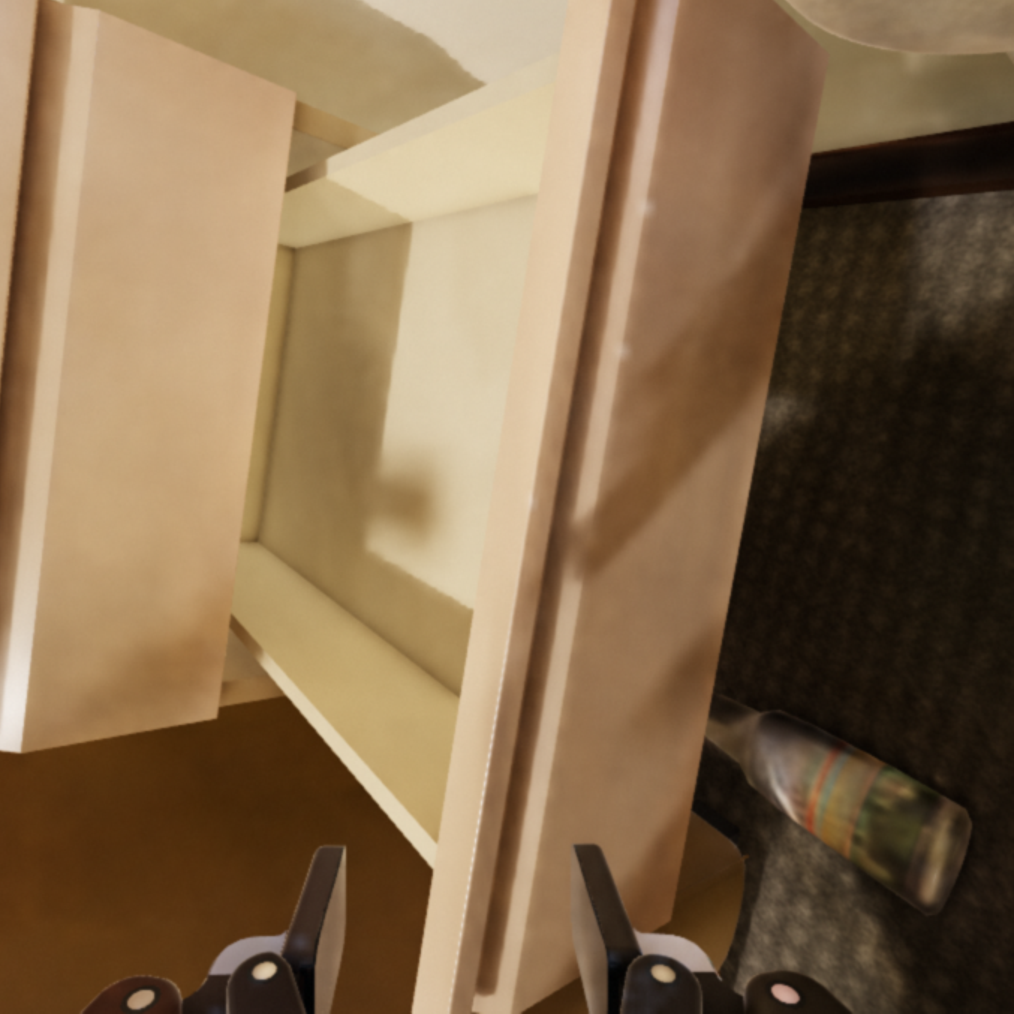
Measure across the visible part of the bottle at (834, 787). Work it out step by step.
Actual size ≈ 8.5 cm
Edge pixels: (807, 830), (860, 750)
Size in pixels = √((860 - 807)² + (830 - 750)²) = 96 px
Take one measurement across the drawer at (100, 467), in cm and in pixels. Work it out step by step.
Actual size ≈ 38.3 cm
Edge pixels: (75, 742), (141, 27)
Size in pixels = √((141 - 75)² + (742 - 27)²) = 718 px
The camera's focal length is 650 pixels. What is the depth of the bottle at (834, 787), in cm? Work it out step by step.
Depth = focal length × actual size / size in pixels = 650 × 8.5 / 96 = 57.6 cm
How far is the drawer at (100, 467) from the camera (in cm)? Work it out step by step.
Depth = focal length × actual size / size in pixels = 650 × 38.3 / 718 = 34.7 cm
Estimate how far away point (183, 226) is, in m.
0.355
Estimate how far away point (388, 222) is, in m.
0.502
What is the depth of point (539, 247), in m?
0.211
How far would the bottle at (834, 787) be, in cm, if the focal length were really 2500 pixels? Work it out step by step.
Depth = focal length × actual size / size in pixels = 2500 × 8.5 / 96 = 221.4 cm
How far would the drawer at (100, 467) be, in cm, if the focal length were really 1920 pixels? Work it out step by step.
Depth = focal length × actual size / size in pixels = 1920 × 38.3 / 718 = 102.4 cm
